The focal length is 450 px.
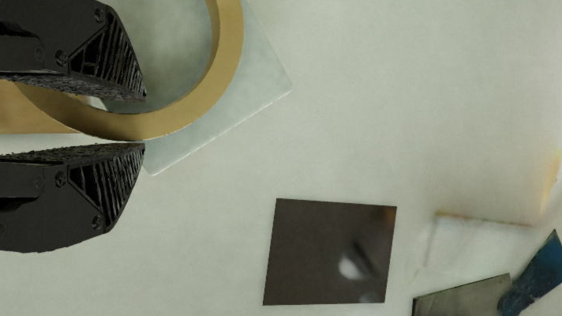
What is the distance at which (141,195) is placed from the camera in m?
0.312

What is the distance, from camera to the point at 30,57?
113 millimetres

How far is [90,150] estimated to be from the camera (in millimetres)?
161

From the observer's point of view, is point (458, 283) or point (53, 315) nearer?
point (53, 315)

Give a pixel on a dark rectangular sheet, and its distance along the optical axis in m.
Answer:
(322, 232), 0.359 m

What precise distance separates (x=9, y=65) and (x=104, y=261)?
0.742 feet

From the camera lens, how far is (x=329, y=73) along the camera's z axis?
0.356 metres

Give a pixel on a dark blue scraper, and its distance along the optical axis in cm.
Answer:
[537, 282], 44.2 cm

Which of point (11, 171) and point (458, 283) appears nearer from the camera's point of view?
point (11, 171)

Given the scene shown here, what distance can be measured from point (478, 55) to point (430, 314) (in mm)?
235

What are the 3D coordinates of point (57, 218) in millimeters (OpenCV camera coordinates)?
(-62, 17, 127)

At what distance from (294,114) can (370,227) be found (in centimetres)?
11.4

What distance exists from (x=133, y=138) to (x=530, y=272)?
41.2 centimetres

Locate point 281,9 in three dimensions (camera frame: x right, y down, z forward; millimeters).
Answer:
(0, -111, 340)

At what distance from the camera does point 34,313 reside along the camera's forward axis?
0.293 metres

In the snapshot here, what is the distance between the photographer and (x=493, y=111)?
0.416 m

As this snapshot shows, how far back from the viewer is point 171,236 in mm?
321

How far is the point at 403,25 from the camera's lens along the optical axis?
14.86 inches

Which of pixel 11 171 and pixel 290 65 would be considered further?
pixel 290 65
